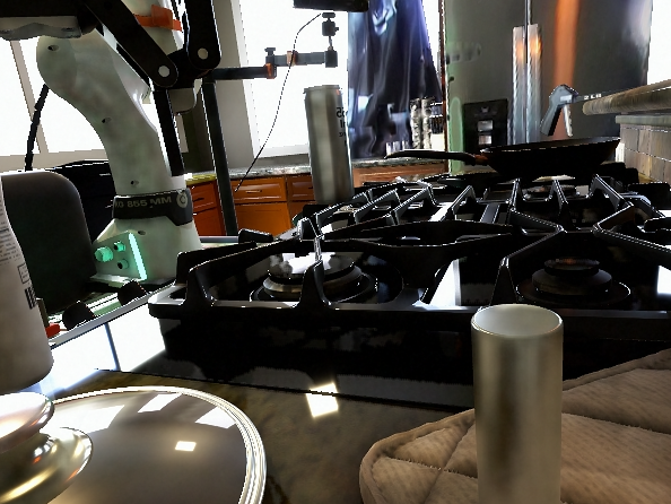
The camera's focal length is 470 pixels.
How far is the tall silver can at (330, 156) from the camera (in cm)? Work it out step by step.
Physical span ~ 15.3 cm
Endpoints: (321, 84), (336, 203)
Apparent span = sqrt((336 - 321)**2 + (203 - 84)**2) = 120 px
Distance from the camera = focal length * physical span / apparent span = 470 * 15.3 / 120 = 59.9 cm
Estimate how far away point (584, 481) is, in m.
0.17
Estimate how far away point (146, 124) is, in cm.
70.8
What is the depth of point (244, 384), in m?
0.29
